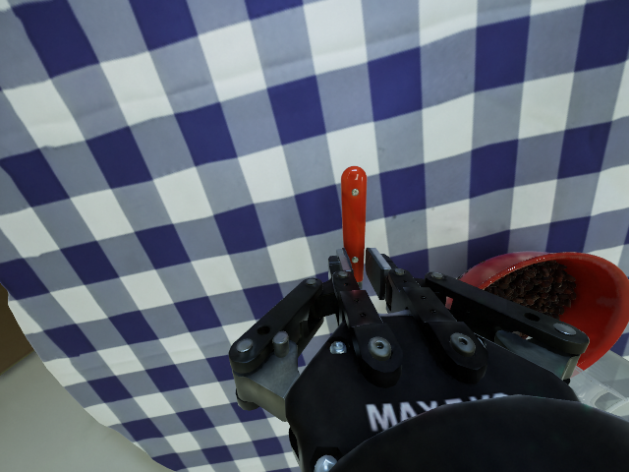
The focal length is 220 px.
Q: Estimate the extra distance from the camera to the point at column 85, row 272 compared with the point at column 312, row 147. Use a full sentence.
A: Seen from the camera, the point at column 85, row 272 lies further off than the point at column 312, row 147 by about 3.9 cm.
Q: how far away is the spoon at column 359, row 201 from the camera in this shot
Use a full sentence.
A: From where the picture was taken, the spoon at column 359, row 201 is about 15.1 cm away.
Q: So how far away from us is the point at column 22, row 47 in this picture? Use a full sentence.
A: As far as I can tell, the point at column 22, row 47 is 16.8 cm from the camera.
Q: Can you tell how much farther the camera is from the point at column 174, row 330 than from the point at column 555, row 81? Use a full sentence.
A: In this image, the point at column 174, row 330 is behind the point at column 555, row 81 by roughly 8.3 cm.
